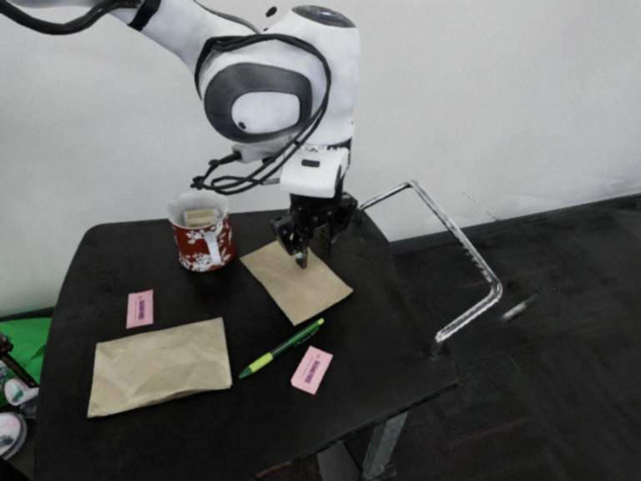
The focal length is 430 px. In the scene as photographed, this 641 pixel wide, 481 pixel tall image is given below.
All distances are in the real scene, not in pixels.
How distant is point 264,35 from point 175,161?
1087mm

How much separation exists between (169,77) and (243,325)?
0.918 meters

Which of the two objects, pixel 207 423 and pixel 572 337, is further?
pixel 572 337

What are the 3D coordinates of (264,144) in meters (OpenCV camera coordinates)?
(-0.075, -0.129, 0.575)

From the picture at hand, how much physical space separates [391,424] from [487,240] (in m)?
1.769

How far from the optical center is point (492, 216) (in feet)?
6.942

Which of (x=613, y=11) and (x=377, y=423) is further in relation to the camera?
(x=613, y=11)

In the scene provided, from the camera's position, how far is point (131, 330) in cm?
59.2

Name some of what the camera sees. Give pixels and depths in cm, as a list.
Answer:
- pink sweetener sachet (307,371): 54.8 cm
- green pen (292,340): 57.4 cm
- grey round dish (15,445): 140.8 cm
- brown paper (302,288): 65.1 cm

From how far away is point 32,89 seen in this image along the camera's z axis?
45.20 inches

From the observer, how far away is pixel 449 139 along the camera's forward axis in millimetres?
1699

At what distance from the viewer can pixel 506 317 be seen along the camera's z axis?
1845 millimetres

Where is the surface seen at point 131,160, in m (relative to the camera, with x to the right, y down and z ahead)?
(-0.601, -0.253, 1.365)

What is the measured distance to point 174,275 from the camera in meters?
0.667

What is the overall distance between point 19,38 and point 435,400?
1669mm

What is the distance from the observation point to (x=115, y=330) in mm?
591

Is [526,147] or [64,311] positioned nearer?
[64,311]

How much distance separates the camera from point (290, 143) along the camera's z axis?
1.405 feet
